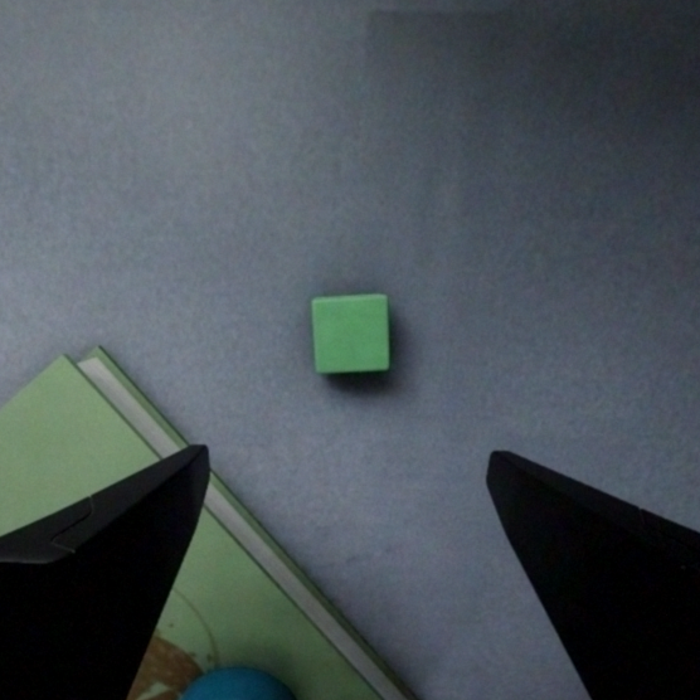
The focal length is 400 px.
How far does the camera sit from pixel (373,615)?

The camera is 18.5 cm from pixel (373,615).

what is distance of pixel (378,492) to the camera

Maybe 17.5 cm.

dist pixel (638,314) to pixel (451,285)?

Around 7.4 cm, point to point.

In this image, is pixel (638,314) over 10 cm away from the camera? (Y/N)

Y

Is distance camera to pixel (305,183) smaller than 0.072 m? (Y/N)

N

